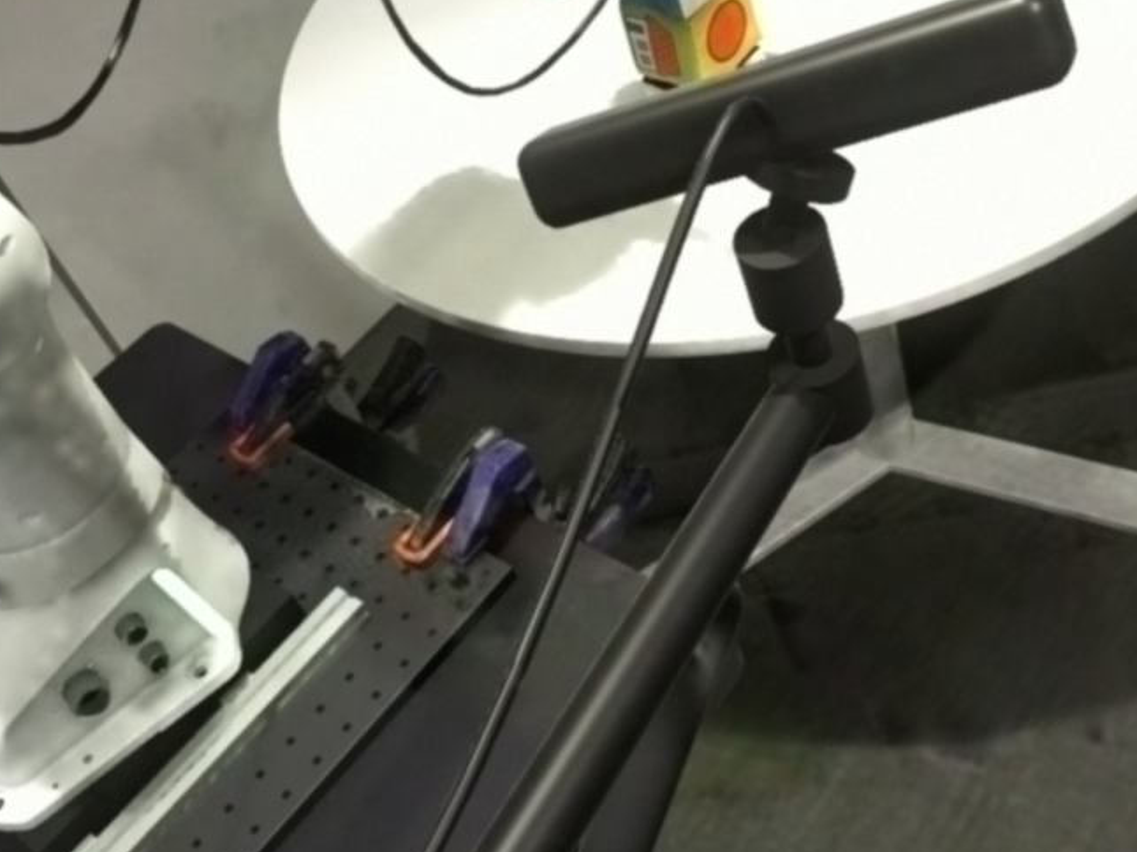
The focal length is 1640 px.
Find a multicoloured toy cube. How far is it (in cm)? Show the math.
Pixel: (694, 44)
Edge pixels: (630, 46), (756, 20)
Apparent size = sqrt((756 - 630)^2 + (46 - 20)^2) = 129 px
True size ≈ 10.6 cm
Depth = focal length * true size / apparent size = 1640 * 10.6 / 129 = 134.8 cm
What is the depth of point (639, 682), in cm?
46.3
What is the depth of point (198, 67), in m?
2.090
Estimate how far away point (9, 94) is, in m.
1.900
